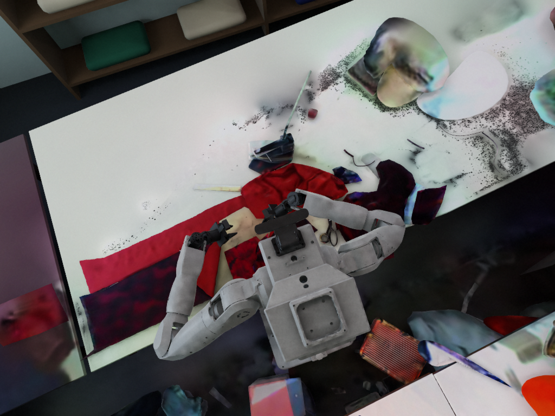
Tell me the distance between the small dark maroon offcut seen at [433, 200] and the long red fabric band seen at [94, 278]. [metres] 1.78 metres
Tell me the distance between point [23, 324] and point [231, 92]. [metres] 1.65 metres
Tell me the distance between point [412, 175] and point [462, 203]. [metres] 0.29 metres
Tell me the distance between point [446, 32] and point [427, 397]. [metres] 2.07 metres
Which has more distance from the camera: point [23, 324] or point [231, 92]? point [231, 92]
